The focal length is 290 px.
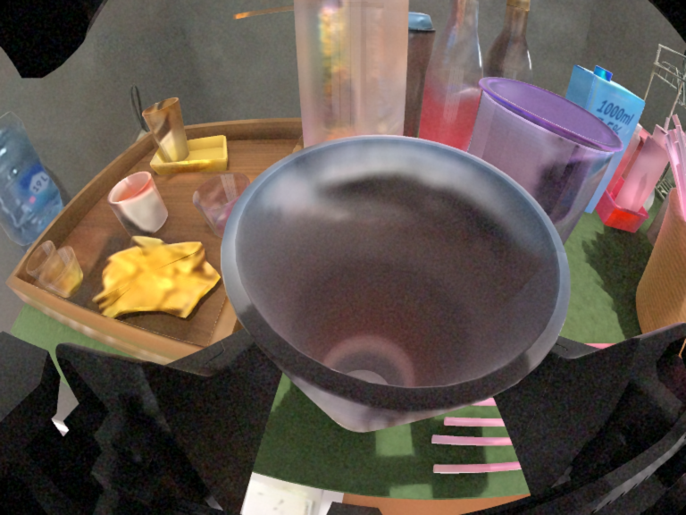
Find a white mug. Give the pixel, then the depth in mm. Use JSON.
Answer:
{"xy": [137, 216], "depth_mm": 278}

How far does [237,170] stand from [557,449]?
433mm

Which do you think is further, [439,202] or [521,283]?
[439,202]

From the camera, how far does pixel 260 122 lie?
0.424m

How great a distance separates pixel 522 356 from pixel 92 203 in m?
0.563

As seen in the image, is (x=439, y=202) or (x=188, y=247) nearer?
(x=439, y=202)

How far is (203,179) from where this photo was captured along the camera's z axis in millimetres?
378

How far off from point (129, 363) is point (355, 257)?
3.80 inches

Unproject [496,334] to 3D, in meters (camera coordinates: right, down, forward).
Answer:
(0.044, 0.022, 0.074)

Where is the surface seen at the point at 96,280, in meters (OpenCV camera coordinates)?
(-0.295, 0.027, 0.261)

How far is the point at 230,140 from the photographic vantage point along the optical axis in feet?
1.490

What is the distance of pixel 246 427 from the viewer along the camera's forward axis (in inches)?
2.61

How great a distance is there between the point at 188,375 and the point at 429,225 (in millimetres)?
90

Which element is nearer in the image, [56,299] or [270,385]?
[270,385]

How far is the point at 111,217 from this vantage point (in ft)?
1.103

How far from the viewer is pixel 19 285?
0.684 ft

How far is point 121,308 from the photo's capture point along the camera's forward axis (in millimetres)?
219

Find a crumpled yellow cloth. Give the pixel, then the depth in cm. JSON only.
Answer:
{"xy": [165, 288], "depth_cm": 23.1}

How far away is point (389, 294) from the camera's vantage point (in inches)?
5.48
